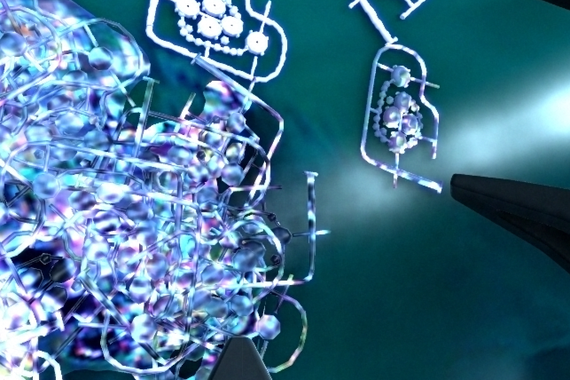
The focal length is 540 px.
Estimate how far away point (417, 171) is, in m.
0.21
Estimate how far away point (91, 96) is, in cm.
16.8
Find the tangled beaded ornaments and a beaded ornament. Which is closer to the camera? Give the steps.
Tangled beaded ornaments: pixel (245, 256), depth: about 16.2 cm
Beaded ornament: pixel (401, 104), depth: about 20.9 cm
Depths: 16.2 < 20.9
Closer to the camera: tangled beaded ornaments
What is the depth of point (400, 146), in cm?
20.6
